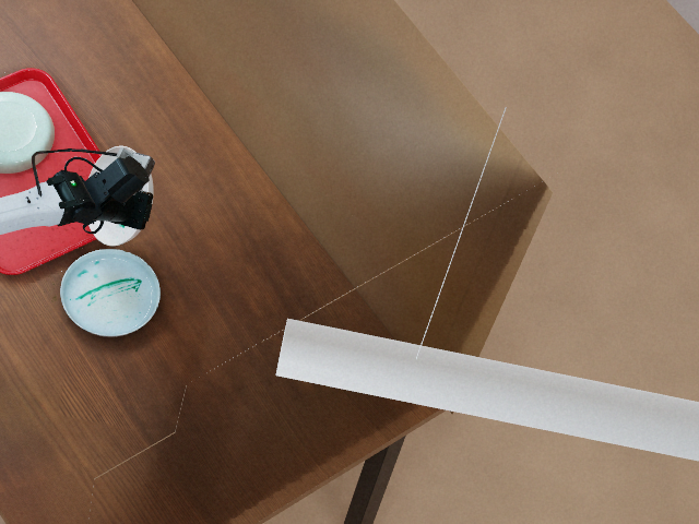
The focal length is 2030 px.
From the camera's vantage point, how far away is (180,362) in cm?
376.4

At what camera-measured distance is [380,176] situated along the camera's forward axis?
11.750 ft

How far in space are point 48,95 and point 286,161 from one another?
0.509 m

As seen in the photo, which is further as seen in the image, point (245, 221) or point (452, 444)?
point (452, 444)

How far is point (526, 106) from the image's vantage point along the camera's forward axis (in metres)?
5.091

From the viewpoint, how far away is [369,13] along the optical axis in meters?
3.345

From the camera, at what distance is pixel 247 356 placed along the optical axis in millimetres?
3788

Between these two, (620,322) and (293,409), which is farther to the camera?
(620,322)

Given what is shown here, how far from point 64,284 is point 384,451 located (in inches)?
27.75

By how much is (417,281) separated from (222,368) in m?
0.412

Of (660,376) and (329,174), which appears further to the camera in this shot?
(660,376)

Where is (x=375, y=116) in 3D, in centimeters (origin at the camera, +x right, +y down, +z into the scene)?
(4.4, -25.0, 349.5)

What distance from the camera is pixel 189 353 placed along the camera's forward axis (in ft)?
12.388

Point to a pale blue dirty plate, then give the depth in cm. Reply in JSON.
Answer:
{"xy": [98, 298], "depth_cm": 379.9}

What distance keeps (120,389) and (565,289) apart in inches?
57.81

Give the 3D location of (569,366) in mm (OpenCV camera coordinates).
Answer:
(513, 243, 4744)

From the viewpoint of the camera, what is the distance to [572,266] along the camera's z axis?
487.8 cm

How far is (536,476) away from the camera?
459.3 cm
